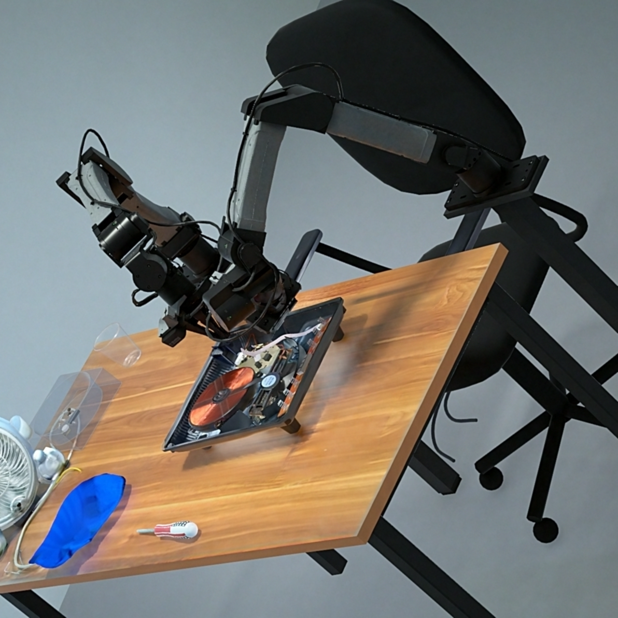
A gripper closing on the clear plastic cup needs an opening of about 6 centimetres.
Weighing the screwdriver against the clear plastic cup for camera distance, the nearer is the screwdriver.
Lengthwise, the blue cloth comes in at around 21 centimetres.
